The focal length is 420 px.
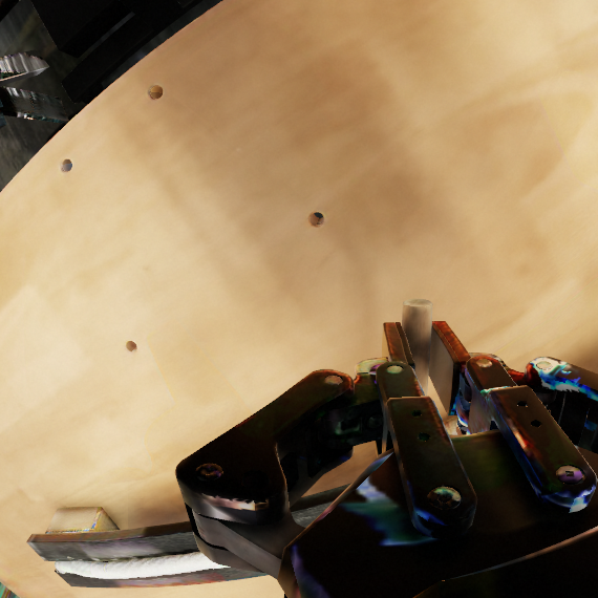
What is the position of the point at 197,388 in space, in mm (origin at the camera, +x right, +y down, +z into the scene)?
(-74, 66, 299)

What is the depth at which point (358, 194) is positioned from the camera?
0.831ft

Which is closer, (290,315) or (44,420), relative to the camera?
(290,315)

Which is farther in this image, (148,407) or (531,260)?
(148,407)

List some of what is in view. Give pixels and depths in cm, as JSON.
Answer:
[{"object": "white strip", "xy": [199, 563], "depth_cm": 26.9}]

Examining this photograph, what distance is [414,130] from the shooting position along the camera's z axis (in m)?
0.24

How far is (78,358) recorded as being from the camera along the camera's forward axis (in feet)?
0.97

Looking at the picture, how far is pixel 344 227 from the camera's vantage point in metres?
0.26

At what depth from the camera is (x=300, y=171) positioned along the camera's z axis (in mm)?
249

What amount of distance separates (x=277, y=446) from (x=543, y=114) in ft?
0.88

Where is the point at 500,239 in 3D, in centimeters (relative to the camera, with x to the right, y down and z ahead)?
(13.6, -3.7, 26.1)

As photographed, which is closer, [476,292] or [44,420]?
[476,292]

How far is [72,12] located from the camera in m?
0.65

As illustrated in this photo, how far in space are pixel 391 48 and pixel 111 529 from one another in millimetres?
462

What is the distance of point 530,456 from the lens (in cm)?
7.2

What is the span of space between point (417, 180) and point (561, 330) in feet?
0.55

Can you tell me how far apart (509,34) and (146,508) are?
48.0cm

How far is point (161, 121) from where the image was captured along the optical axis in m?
0.24
